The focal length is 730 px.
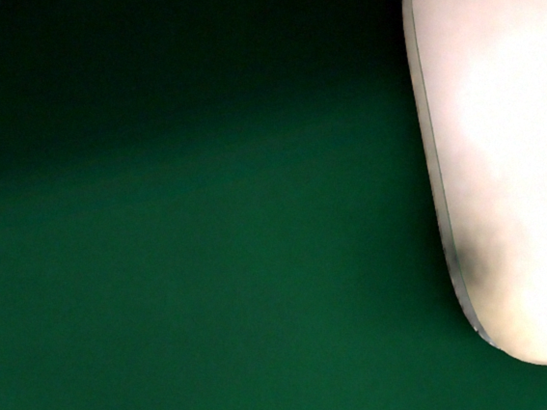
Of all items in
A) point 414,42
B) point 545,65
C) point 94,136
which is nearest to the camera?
point 545,65

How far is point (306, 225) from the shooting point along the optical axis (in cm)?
17.5

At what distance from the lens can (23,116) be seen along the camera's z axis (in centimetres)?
17.7

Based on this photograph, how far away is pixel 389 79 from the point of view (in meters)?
0.18

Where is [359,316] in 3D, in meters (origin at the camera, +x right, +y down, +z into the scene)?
(0.020, 0.026, 0.174)

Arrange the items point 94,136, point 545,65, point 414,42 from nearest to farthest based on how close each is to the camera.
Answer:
point 545,65 < point 414,42 < point 94,136

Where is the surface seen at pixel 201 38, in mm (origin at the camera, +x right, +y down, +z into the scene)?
(-18, -41, 177)

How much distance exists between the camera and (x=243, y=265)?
0.573ft

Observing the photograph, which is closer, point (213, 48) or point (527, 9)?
point (527, 9)

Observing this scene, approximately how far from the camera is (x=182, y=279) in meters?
0.17

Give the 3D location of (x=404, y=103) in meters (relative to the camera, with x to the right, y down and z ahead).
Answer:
(0.031, -0.024, 0.175)

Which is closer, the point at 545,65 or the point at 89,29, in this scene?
the point at 545,65

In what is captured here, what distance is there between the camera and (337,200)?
0.17 metres

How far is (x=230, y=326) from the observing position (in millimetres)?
174

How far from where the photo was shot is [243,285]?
17.5cm

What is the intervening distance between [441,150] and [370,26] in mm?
45

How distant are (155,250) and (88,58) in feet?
0.16

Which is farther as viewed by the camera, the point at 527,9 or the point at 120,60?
the point at 120,60

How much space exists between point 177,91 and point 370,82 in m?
0.05

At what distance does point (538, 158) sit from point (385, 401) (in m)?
0.07

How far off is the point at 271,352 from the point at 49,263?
5.8cm

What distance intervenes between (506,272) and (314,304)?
0.167 feet

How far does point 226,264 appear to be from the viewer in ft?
0.57
